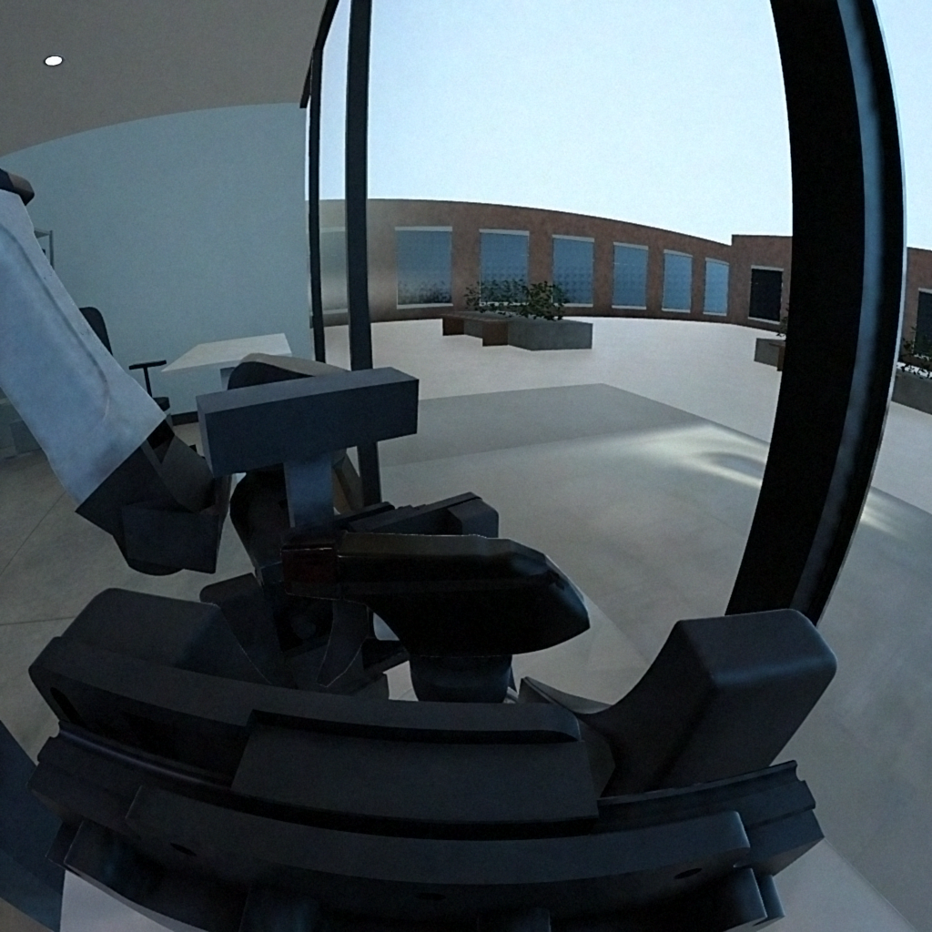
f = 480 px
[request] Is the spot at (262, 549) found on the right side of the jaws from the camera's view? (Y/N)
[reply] N
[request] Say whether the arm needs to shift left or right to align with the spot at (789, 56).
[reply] Relative to the gripper, the spot at (789, 56) is on the right.
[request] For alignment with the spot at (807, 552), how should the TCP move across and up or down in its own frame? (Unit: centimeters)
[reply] Aligning the claw with the spot at (807, 552) in the gripper's own frame takes 20.4 cm right and 1.1 cm down.
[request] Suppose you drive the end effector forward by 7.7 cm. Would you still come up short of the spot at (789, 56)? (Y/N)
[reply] Y
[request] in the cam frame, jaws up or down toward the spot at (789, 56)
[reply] For the fingers to point right at the spot at (789, 56), the wrist-cam view says move up.
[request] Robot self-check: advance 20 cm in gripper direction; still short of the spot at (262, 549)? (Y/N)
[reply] N
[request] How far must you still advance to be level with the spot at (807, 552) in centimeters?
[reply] Depth-wise, along the approach, the spot at (807, 552) lies in front of the fingers by 8.2 cm.
